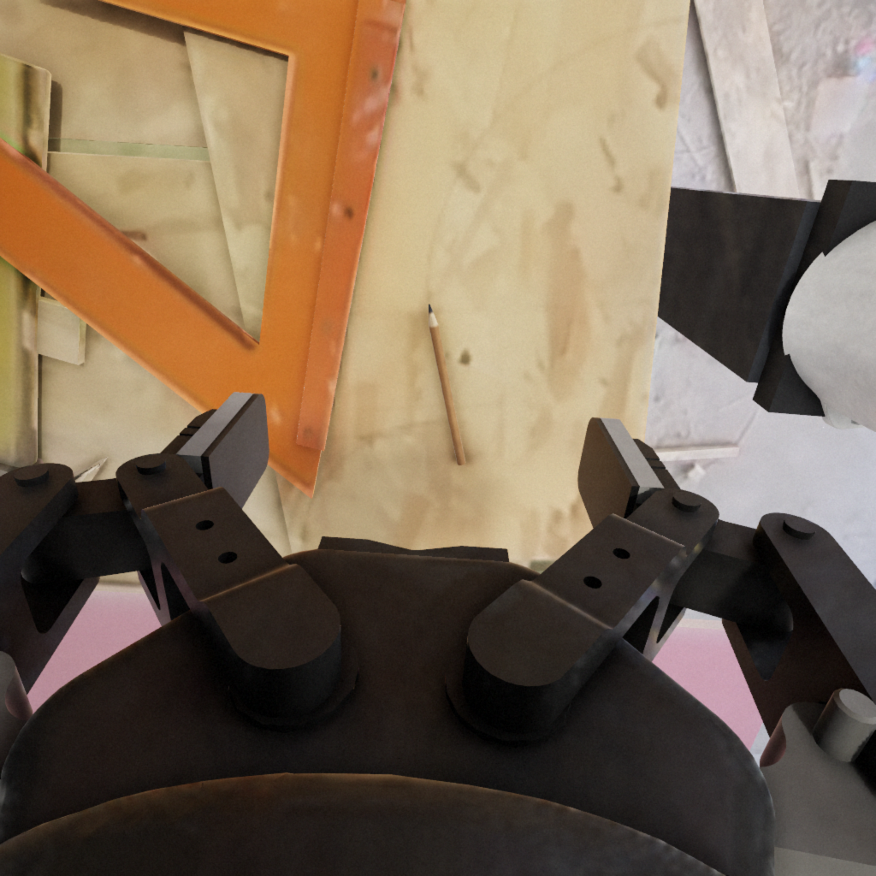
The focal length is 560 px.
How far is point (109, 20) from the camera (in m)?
0.367
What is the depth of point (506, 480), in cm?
47.7
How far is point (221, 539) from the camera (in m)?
0.079
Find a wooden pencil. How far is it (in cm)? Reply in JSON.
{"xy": [455, 442], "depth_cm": 45.7}
